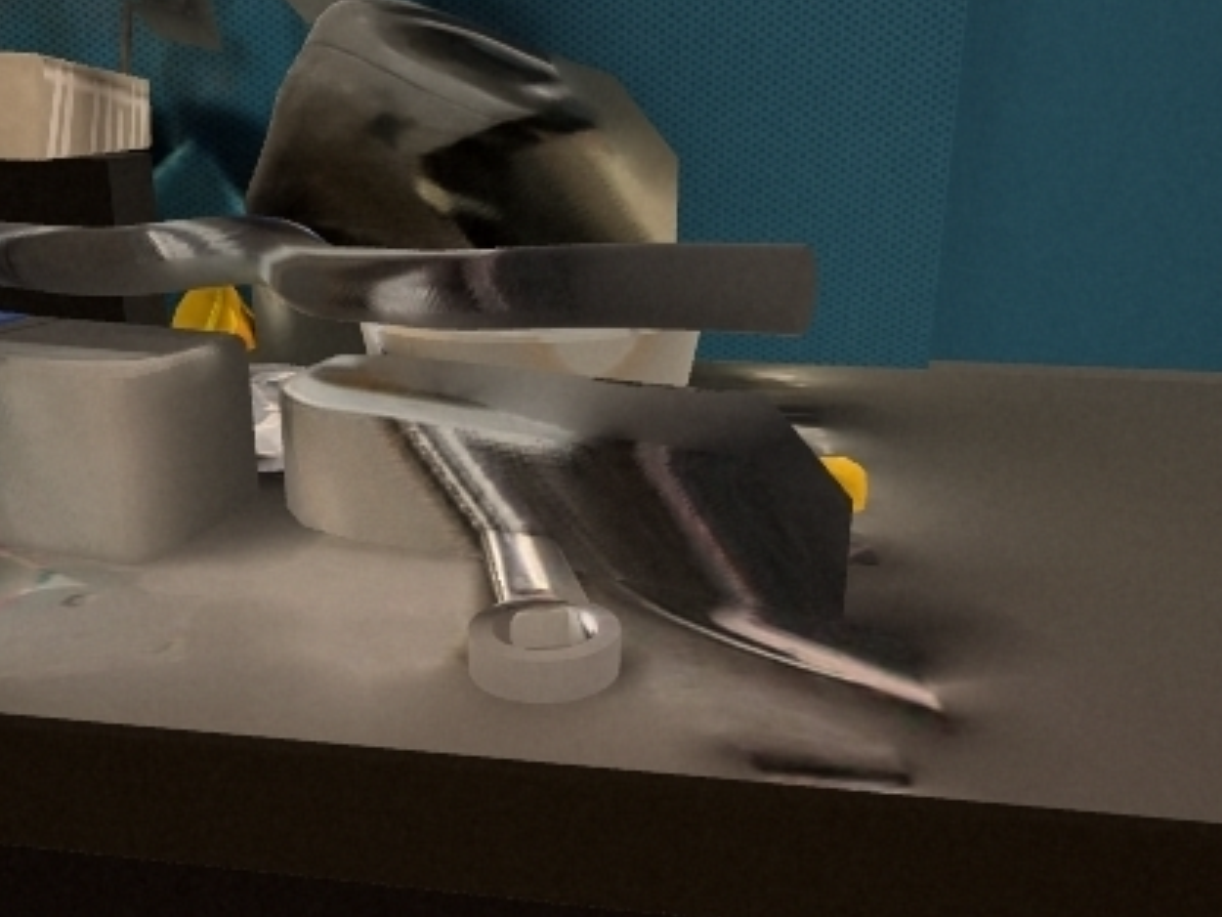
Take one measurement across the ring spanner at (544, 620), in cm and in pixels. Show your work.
Real size ≈ 3.9 cm
Opposite edges: (478, 612), (620, 630)
Size in pixels = √((620 − 478)² + (630 − 612)²) = 143 px
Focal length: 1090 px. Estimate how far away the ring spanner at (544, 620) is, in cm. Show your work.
Depth = focal length × real size / size in pixels = 1090 × 3.9 / 143 = 29.7 cm
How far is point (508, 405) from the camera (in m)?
0.355
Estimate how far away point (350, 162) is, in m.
0.577
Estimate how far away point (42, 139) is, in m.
0.438
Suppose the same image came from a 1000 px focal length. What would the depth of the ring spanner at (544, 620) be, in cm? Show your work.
Depth = focal length × real size / size in pixels = 1000 × 3.9 / 143 = 27.3 cm
